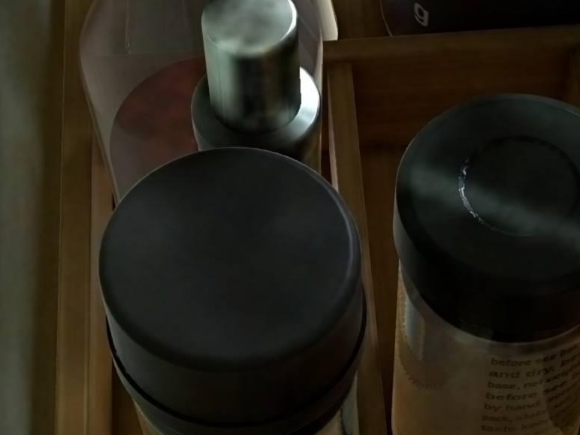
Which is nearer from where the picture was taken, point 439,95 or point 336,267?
point 336,267

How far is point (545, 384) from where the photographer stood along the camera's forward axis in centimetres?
33.3

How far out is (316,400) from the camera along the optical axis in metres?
0.279

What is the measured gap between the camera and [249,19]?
0.280 m

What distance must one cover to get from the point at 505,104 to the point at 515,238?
32 mm

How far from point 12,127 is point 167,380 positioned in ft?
0.379

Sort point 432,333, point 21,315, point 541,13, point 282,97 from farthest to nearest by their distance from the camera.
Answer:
point 541,13, point 21,315, point 432,333, point 282,97

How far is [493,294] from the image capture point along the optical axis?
0.985 ft

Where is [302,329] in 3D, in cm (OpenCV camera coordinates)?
(0.2, 1.8, 26.4)

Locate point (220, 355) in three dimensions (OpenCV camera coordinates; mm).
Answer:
(-11, 22, 262)

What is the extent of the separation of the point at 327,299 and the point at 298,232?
1.4cm

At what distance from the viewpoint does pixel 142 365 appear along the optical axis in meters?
0.272

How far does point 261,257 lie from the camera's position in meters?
0.271

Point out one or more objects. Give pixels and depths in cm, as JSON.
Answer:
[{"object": "jar", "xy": [194, 357], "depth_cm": 26.2}]

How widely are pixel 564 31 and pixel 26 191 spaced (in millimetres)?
144

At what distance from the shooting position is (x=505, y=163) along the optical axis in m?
0.314

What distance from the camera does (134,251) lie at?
0.896 feet

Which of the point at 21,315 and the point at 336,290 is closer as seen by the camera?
the point at 336,290
